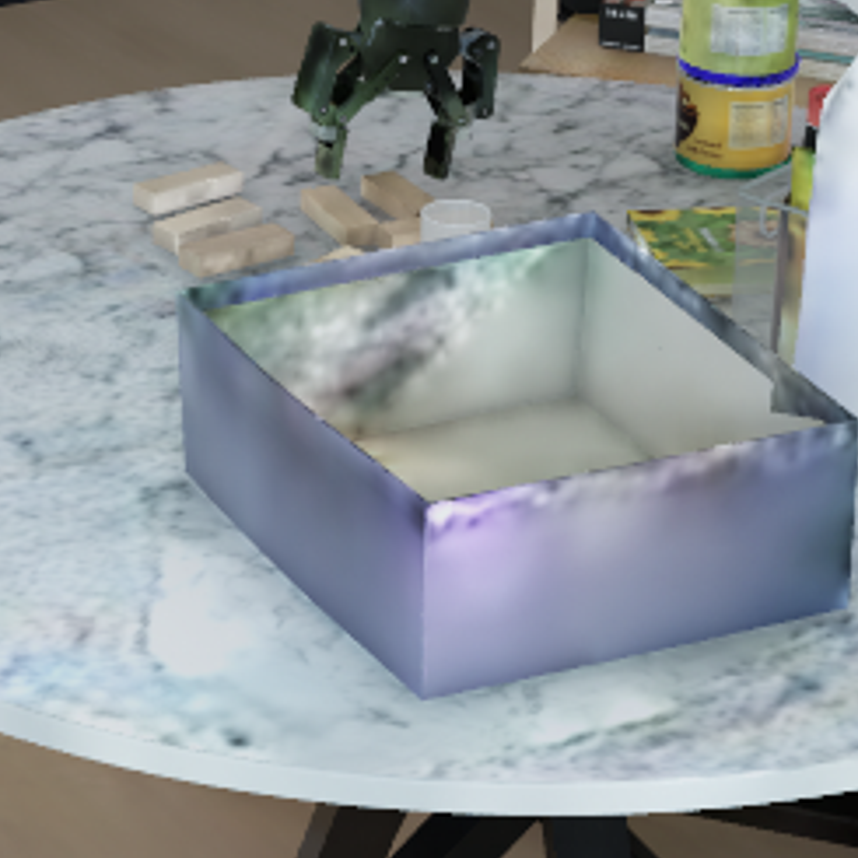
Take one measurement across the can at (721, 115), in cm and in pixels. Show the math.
Physical span ≈ 8.1 cm
Opposite edges: (676, 112), (790, 122)
Apparent span = sqrt((790 - 676)^2 + (122 - 112)^2) = 114 px
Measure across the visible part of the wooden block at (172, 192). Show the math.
Physical span ≈ 7.8 cm
Opposite edges: (133, 202), (241, 175)
Apparent span = sqrt((241 - 133)^2 + (202 - 175)^2) = 111 px
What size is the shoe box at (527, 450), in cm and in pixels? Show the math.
Physical span ≈ 34.6 cm
Opposite edges: (221, 510), (826, 393)
Apparent span = sqrt((826 - 221)^2 + (510 - 393)^2) = 616 px
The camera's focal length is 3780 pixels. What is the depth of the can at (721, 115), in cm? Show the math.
Distance = focal length * physical span / apparent span = 3780 * 8.1 / 114 = 268.6 cm
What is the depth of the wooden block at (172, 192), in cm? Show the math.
Distance = focal length * physical span / apparent span = 3780 * 7.8 / 111 = 265.6 cm
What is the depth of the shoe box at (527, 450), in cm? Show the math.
Distance = focal length * physical span / apparent span = 3780 * 34.6 / 616 = 212.3 cm
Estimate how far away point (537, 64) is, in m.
2.941
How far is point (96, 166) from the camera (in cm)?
263.5
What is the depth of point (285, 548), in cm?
207.2
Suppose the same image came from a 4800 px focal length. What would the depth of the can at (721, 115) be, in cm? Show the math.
Distance = focal length * physical span / apparent span = 4800 * 8.1 / 114 = 341.1 cm
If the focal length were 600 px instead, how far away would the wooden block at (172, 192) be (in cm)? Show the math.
Distance = focal length * physical span / apparent span = 600 * 7.8 / 111 = 42.2 cm
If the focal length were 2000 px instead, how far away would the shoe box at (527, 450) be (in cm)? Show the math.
Distance = focal length * physical span / apparent span = 2000 * 34.6 / 616 = 112.3 cm
